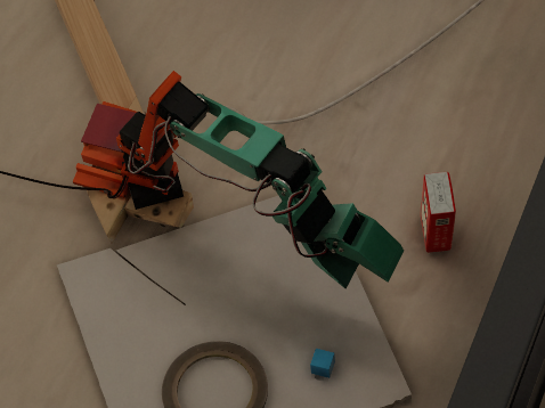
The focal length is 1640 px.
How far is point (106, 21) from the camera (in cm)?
188.9
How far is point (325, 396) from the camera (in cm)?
165.9
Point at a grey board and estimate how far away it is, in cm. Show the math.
Pixel: (258, 259)
Opposite edges: (99, 382), (362, 286)
Size in the image = √((362 − 99)² + (382 − 286)²) = 280 px
Physical size ≈ 29.0 cm
Distance = focal length × physical size / size in the image = 1640 × 29.0 / 280 = 169.9 cm
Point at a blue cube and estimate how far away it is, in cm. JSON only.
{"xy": [322, 361], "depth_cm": 165.4}
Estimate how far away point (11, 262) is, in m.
1.75
